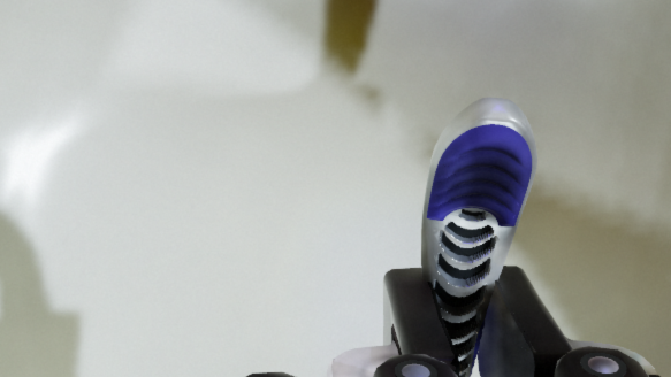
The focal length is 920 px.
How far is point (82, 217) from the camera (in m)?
0.23
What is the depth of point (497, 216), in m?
0.15
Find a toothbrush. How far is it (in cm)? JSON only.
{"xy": [463, 186], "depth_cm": 14.6}
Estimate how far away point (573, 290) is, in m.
0.25
